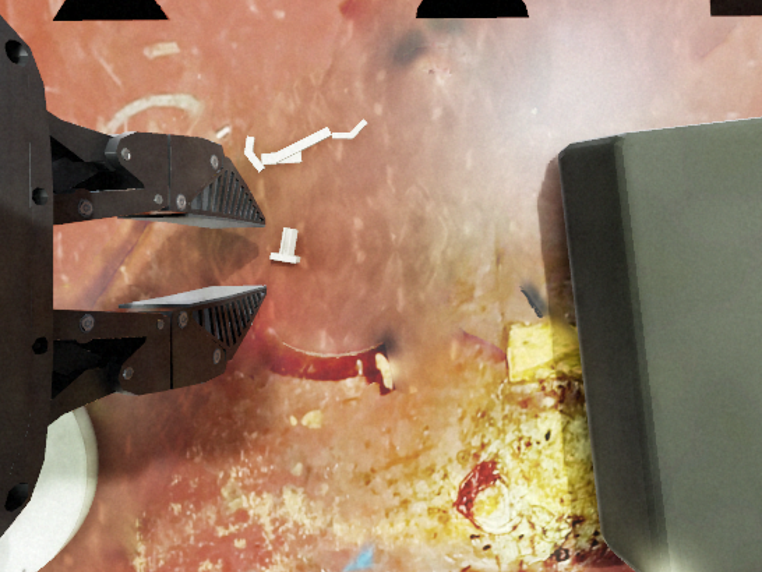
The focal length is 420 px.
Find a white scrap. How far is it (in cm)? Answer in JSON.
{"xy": [317, 136], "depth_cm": 23.8}
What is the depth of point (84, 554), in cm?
23.9
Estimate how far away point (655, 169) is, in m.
0.178
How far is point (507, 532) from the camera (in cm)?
23.3
